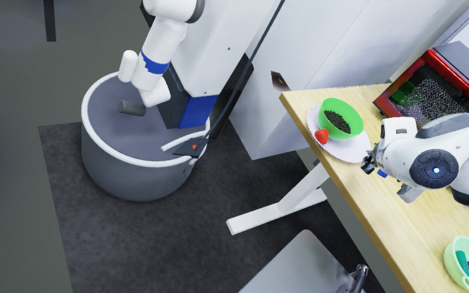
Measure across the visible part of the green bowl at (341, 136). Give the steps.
True span ≈ 15.5 cm
Edge pixels: (321, 103), (355, 136)
Span in the image = √((355 − 321)² + (136 − 103)²) = 47 px
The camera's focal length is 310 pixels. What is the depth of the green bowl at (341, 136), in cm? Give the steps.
Distance = focal length × true span / span in the image = 310 × 15.5 / 47 = 102.2 cm
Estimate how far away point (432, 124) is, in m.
0.589
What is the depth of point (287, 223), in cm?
176.6
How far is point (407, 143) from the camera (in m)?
0.586
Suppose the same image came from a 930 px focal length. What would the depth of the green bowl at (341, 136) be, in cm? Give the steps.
Distance = focal length × true span / span in the image = 930 × 15.5 / 47 = 306.7 cm
